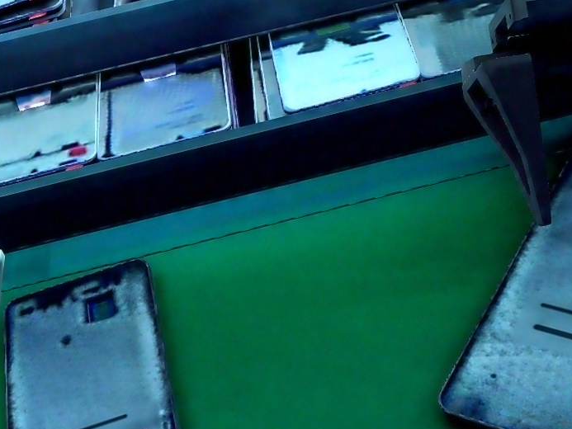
Can you measure the spot at pixel (149, 32) to the black tray located at (144, 186)?
Answer: My estimate is 0.099 m.
How far off is the black tray located at (144, 186) from whoever took this picture?
Answer: 0.574 m, roughly.
Find the distance between the spot at pixel (43, 97) and the camera.
Answer: 0.633 m, roughly.
Find out if the spot at pixel (149, 32) is farther than 0.4 m from the camera
Reply YES or NO.
Answer: YES
Measure how much further back the spot at pixel (148, 84) is relative to the spot at pixel (355, 372).
Answer: Depth difference is 0.141 m.
